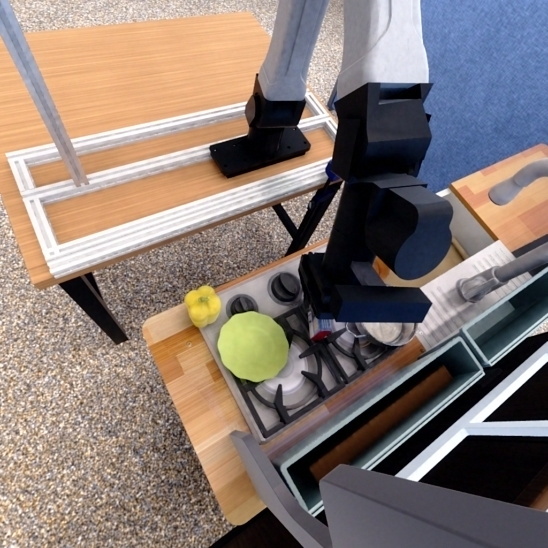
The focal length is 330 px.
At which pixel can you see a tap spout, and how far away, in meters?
[504, 188], 0.511 meters

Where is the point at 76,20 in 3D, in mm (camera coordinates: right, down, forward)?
(-896, -1148, 1491)

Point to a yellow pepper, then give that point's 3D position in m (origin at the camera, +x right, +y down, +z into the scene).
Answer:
(210,307), at (-0.084, 0.044, 0.431)

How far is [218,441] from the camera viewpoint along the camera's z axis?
43.1 centimetres

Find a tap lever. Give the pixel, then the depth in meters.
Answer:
(479, 290), 0.540 meters

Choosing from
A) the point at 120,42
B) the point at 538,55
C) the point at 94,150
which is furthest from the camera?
the point at 538,55

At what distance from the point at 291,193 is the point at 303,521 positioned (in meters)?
0.519

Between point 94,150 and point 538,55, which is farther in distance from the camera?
point 538,55

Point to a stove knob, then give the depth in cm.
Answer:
[284,283], 51.0 cm

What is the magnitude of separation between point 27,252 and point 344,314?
0.472 meters

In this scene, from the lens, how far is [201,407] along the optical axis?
44.4cm

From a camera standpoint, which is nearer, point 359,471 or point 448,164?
point 359,471

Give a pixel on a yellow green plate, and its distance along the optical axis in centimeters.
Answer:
[261, 347], 46.0 centimeters

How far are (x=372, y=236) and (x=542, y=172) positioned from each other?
1.134ft

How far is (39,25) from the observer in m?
1.431

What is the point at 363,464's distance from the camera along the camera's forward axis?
0.999ft

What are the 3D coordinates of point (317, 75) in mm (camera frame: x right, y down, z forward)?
(220, -1014, 1684)

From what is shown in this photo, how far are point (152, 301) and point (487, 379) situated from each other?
90.1 centimetres

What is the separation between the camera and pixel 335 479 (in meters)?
0.117

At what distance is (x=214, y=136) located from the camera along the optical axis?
2.157ft

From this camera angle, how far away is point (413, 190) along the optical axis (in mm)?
284

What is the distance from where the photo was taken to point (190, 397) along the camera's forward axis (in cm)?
44.7
